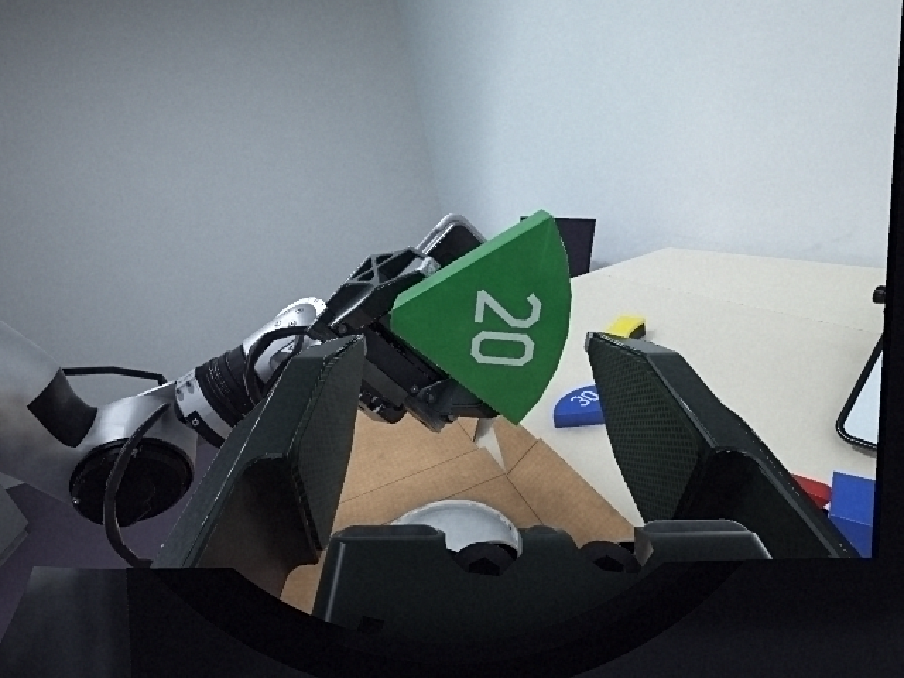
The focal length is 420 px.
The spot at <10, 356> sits 273 mm from the gripper's fingertips.
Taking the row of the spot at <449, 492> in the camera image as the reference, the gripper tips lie above it.
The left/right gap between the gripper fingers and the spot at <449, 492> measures 6 mm left.
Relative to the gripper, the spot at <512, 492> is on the right.
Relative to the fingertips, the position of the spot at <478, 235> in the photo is higher.
